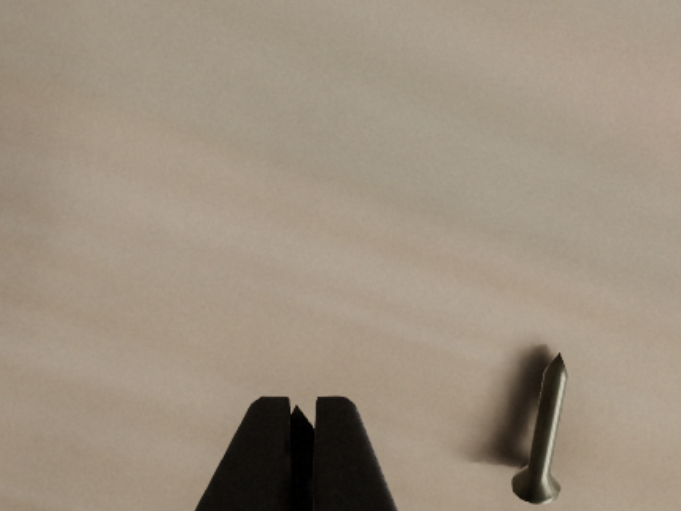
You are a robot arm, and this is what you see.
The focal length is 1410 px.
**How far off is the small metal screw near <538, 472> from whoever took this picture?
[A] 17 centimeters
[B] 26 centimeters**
[A] 17 centimeters

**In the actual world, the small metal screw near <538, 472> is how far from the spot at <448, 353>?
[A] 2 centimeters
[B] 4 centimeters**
[A] 2 centimeters

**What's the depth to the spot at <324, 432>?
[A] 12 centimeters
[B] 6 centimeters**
[A] 12 centimeters

